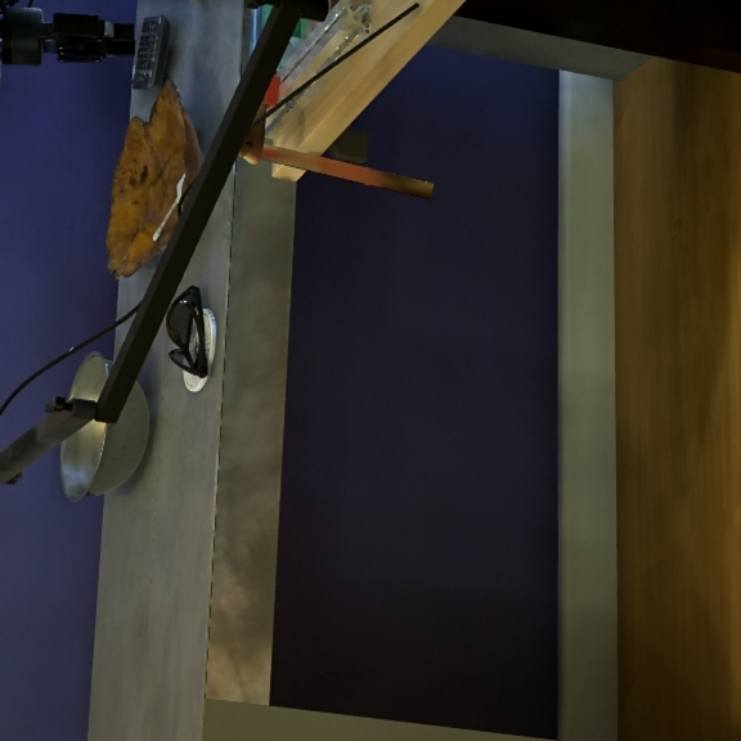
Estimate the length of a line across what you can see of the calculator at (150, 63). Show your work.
Physical size ≈ 10.0 cm
Edge pixels: (146, 89), (158, 16)
Size in the image = √((158 - 146)² + (89 - 16)²) = 74 px
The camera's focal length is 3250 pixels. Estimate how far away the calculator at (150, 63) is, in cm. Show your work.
Depth = focal length · physical size / size in the image = 3250 · 10.0 / 74 = 439.2 cm
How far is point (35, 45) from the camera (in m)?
4.18
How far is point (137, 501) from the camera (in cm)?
422.2
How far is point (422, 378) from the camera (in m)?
4.60
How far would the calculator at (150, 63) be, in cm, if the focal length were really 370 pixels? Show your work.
Depth = focal length · physical size / size in the image = 370 · 10.0 / 74 = 50.0 cm
